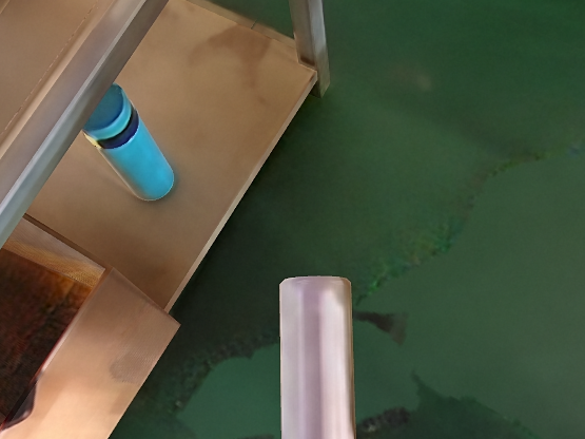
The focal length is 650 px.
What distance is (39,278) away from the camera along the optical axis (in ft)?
2.888

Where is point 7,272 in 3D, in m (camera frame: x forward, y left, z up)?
(0.885, 0.392, -0.073)

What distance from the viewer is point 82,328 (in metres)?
0.576

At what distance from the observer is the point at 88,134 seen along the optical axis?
2.357 ft

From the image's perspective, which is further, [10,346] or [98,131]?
[10,346]

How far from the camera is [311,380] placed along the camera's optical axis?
0.444 ft

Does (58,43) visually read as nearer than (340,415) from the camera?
No

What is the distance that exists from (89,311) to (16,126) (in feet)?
0.622

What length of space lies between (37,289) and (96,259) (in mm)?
353

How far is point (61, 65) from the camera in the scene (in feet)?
1.535

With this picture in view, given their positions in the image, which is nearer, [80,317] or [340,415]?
[340,415]

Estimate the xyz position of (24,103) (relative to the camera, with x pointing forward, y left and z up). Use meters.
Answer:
(0.449, 0.186, 0.080)

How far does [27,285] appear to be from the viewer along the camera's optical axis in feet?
2.880

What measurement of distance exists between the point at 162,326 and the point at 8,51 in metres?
0.413

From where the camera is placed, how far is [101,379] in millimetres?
686

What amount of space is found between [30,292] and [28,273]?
0.089ft

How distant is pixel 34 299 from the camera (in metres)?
0.871
